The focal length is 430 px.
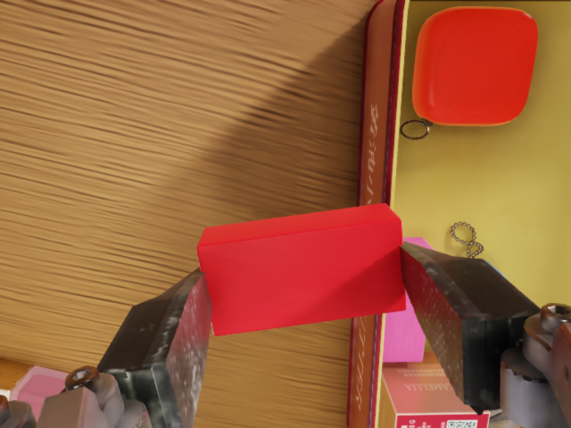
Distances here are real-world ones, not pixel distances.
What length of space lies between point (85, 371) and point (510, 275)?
0.699ft

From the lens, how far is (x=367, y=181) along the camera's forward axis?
0.191m

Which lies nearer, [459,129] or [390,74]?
[390,74]

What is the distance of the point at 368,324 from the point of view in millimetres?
192

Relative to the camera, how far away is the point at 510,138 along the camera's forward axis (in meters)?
0.203

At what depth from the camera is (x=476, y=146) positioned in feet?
0.667

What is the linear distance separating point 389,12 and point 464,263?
9.7cm

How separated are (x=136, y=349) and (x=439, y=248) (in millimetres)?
171

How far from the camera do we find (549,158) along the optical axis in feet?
0.675

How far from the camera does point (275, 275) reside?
12.7 cm

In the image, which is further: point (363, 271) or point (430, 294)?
point (363, 271)

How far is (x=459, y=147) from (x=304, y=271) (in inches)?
4.64

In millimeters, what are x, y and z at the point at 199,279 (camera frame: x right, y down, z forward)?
(-23, 18, 117)

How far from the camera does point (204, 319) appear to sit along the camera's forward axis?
11.6 cm

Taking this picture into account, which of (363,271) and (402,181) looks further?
(402,181)

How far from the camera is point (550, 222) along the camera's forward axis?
0.215 metres

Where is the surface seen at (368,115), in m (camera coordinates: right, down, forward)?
(0.036, -0.043, 0.188)

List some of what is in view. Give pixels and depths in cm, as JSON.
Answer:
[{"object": "small blue keychain box", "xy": [468, 243], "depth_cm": 21.3}, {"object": "red block", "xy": [337, 268], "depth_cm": 12.7}, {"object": "red rounded square case", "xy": [456, 79], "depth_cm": 17.5}]
